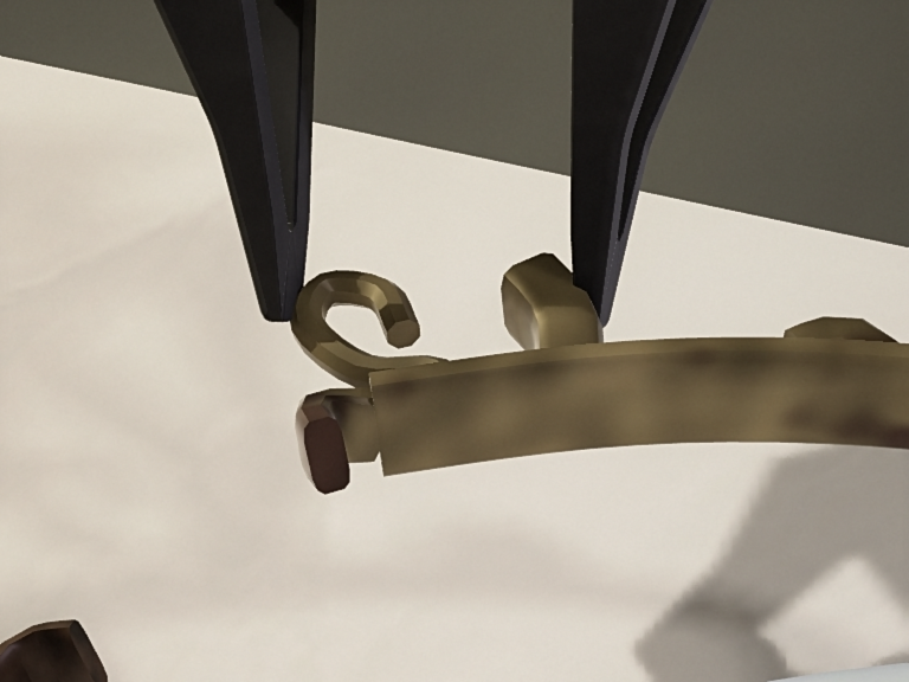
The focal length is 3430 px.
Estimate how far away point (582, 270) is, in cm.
54.3
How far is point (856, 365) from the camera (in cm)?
52.0
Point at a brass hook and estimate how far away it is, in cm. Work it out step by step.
Position in the image: (516, 390)
Endpoints: (341, 380), (892, 338)
Apparent size = √((892 − 341)² + (380 − 338)²) = 553 px
True size ≈ 8.8 cm
Depth = focal length × true size / apparent size = 3430 × 8.8 / 553 = 54.6 cm
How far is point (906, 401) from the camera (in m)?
0.52
